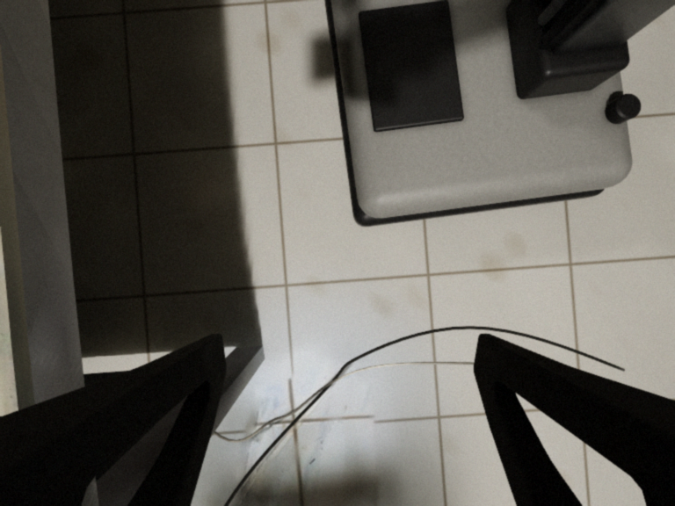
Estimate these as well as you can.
How far forward must the end effector still travel before its fingertips draw level with point <157, 435>? Round it. Use a full sentence.
Ignoring sideways offset, point <157, 435> is ahead of the fingertips along the approach axis by 9 inches.
How far forward must the end effector still travel before its fingertips draw level with point <14, 201>? Round it. Use a full sentence.
Ignoring sideways offset, point <14, 201> is ahead of the fingertips along the approach axis by 5 inches.
How far forward must the end effector still travel before its fingertips draw level with point <19, 269>? Round it. Use a full sentence.
Ignoring sideways offset, point <19, 269> is ahead of the fingertips along the approach axis by 4 inches.
Say the move that gets the fingers lined up with point <14, 201>. Round it. Use a full sentence.
In its own frame, the gripper should go toward point <14, 201> by 8 inches left and 1 inch up.
distance left right from fingers to point <157, 435>? Round it. Use a full sentence.
The lateral move that lines the hand up with point <157, 435> is 8 inches left.
